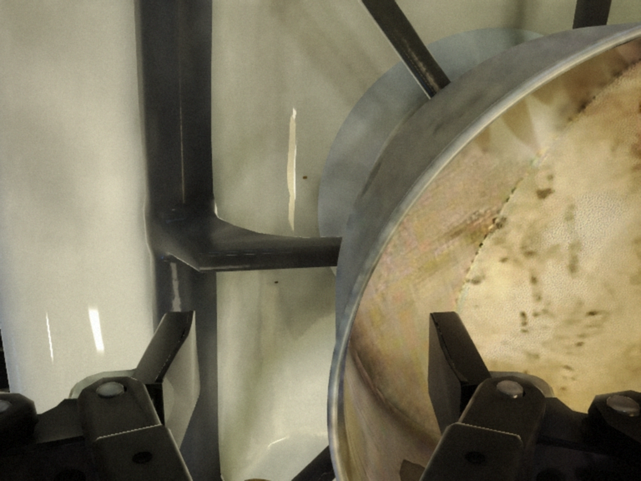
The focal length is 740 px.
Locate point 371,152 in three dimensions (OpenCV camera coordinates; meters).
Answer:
(0.017, -0.029, 0.240)

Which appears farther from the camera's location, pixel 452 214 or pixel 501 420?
pixel 452 214

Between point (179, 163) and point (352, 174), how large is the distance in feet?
0.197

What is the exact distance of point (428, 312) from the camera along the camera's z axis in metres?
0.220

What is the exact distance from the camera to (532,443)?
12.0cm

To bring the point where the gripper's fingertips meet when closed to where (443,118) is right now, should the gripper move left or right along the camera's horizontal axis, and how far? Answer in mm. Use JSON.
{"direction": "right", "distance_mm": 29}

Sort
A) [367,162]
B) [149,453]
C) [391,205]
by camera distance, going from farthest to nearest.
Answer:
[367,162], [391,205], [149,453]

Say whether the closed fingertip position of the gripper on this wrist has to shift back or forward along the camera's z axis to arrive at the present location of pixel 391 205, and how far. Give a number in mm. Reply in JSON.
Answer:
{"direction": "back", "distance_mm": 26}

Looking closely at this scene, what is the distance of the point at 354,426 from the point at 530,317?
0.073m

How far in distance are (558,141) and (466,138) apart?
0.262 feet

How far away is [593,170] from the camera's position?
21.2cm

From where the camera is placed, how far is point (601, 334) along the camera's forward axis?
23.6 centimetres

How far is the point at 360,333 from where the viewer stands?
0.717ft

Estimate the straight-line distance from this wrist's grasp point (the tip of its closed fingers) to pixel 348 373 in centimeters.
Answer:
2.3

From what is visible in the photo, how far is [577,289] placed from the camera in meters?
0.227

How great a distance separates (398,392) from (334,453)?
72 mm

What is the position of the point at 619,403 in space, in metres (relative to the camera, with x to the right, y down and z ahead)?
(0.051, 0.028, 0.126)

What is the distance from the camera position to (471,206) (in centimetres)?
20.9

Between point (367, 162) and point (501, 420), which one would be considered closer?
point (501, 420)

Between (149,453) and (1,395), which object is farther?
(1,395)

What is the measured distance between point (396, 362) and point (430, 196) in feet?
0.177

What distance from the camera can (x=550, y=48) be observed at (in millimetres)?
162

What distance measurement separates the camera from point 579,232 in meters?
0.219

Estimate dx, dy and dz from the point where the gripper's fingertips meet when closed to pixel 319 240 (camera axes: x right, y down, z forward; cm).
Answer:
(0.1, -2.5, 2.9)

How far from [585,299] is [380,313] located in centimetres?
6.6

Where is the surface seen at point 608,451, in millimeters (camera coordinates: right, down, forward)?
(48, 35, 124)

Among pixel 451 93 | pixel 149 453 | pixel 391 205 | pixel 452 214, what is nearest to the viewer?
pixel 149 453
